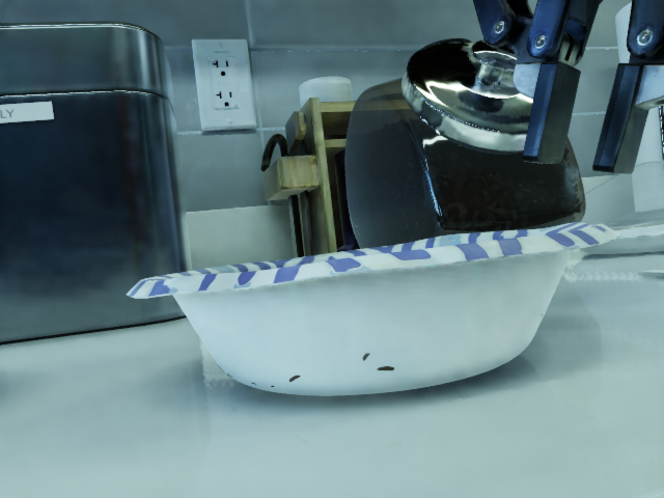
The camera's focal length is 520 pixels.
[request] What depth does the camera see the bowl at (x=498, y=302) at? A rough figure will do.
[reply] 0.13 m
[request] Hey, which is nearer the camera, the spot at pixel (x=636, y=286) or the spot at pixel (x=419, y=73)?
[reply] the spot at pixel (x=636, y=286)
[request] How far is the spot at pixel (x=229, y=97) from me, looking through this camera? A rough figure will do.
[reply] 0.66 m
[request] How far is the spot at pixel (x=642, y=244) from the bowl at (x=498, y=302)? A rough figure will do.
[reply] 0.46 m
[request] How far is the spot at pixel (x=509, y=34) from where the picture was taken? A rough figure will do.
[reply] 0.20 m
